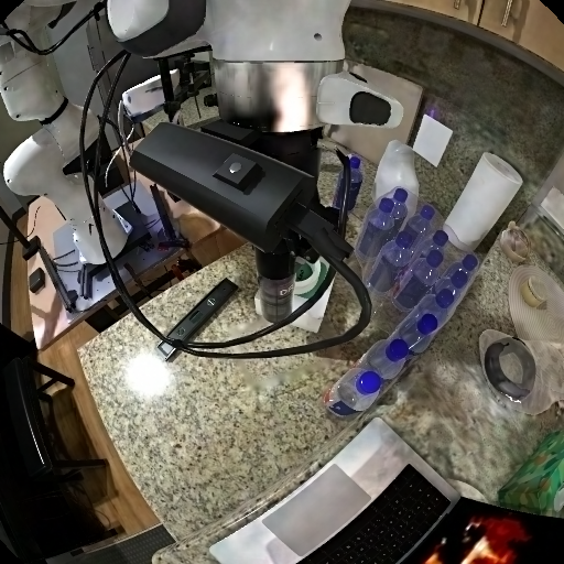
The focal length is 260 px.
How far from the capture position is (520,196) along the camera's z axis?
1.715 feet

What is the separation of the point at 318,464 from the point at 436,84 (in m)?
0.98

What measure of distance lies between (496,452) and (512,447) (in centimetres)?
4.9

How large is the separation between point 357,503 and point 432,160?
3.079ft

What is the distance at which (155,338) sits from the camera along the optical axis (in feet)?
1.69

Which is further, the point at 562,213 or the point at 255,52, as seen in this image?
the point at 562,213

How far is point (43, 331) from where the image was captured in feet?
1.76

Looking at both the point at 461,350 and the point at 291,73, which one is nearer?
the point at 291,73

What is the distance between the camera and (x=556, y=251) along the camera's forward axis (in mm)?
478

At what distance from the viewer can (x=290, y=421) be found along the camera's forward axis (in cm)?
43.7

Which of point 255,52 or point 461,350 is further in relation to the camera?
point 461,350

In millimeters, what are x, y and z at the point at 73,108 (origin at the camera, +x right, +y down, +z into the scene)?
(-431, -358, 335)

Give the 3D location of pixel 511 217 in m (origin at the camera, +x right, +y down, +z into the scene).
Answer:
(0.714, -0.200, 0.581)

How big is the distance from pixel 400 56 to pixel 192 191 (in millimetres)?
913

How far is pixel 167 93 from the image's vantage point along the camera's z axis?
1.771 feet

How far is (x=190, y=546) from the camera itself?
0.714 feet

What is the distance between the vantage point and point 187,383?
467 mm
